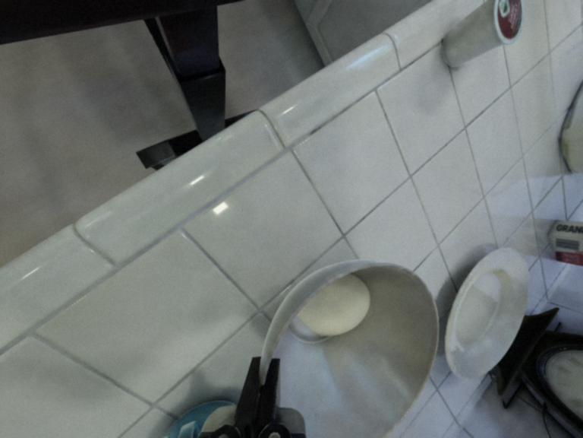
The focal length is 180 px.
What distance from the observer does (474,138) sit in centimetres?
25.0

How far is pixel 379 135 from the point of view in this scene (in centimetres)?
19.6

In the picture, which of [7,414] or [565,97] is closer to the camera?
[7,414]

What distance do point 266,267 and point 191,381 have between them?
0.117 metres

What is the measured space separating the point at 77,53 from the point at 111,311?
47.99 inches

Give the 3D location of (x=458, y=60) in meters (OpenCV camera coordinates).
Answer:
(0.186, -0.176, 0.205)

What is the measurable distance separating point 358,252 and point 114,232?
21.5cm

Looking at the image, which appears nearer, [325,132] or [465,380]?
[325,132]

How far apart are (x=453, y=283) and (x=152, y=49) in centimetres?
134.6

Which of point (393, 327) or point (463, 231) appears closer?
point (393, 327)

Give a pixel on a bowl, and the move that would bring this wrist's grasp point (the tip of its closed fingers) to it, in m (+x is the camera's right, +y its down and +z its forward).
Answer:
(342, 382), offset (0.055, 0.040, 0.040)

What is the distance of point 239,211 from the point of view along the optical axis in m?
0.157

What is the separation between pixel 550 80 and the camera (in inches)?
11.66

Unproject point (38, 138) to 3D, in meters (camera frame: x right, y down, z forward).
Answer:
(-1.026, -0.328, 0.748)

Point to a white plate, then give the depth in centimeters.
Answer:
[473, 355], 29.4 centimeters

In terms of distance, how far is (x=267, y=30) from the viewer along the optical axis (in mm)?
983

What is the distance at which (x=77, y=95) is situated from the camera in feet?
2.527

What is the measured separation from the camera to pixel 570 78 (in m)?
0.317

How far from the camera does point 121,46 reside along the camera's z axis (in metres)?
0.796
